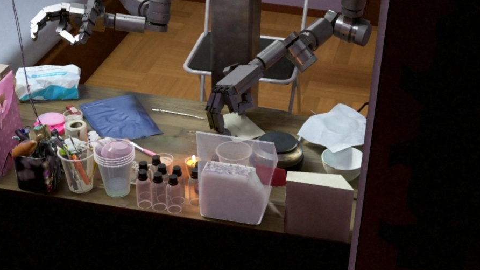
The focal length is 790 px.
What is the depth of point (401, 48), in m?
1.061
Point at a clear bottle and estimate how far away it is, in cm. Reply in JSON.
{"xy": [145, 184], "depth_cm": 195.1}
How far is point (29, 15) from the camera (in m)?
3.568
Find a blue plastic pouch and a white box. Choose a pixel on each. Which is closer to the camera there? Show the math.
Blue plastic pouch: at (133, 116), depth ≈ 232.4 cm
White box: at (318, 215), depth ≈ 190.2 cm
Comparison: 190.2 < 232.4
Closer: white box
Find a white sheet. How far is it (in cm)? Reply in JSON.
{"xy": [339, 128], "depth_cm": 224.5}
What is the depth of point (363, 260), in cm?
128.3
